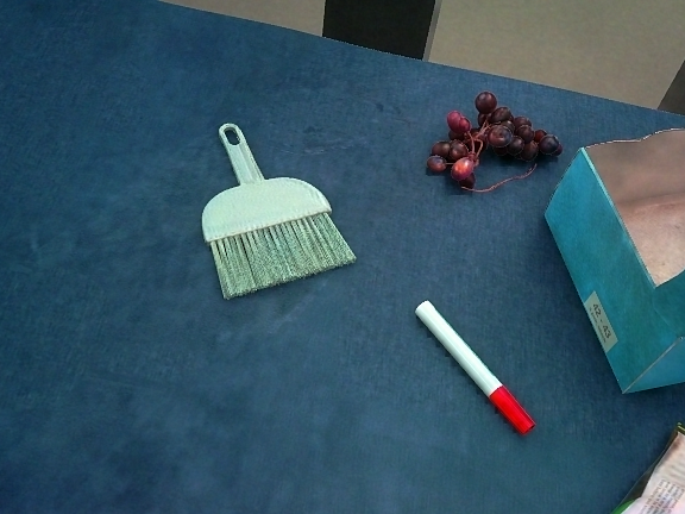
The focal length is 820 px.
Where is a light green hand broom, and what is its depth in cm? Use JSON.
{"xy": [299, 196], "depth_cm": 76.4}
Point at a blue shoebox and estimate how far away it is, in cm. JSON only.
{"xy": [670, 237], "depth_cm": 81.9}
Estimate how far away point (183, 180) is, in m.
0.763
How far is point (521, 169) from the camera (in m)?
0.842
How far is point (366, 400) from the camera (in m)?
0.669
